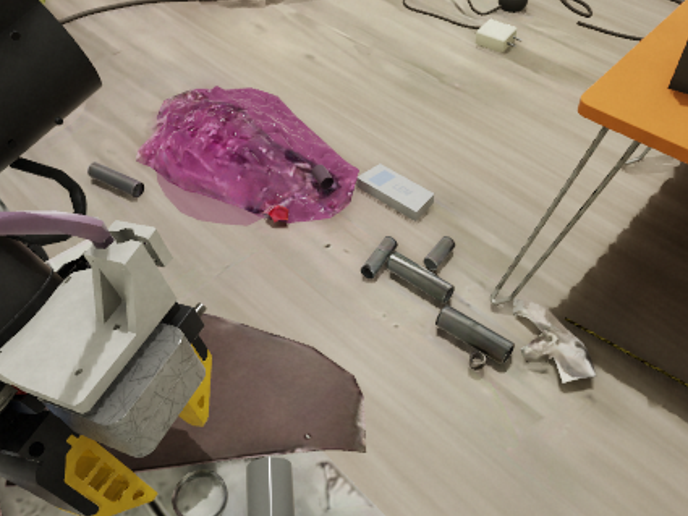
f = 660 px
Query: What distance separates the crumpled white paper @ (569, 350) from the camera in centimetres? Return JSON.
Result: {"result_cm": 72.7}
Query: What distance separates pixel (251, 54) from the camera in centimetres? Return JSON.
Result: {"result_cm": 118.8}
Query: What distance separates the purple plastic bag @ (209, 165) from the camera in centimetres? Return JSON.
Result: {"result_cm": 93.7}
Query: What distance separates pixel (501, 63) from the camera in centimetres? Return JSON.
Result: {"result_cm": 114.6}
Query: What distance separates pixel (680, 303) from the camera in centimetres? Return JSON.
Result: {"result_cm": 80.3}
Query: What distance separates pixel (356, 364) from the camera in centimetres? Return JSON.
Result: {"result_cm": 76.0}
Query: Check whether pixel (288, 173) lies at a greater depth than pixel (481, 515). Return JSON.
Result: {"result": true}
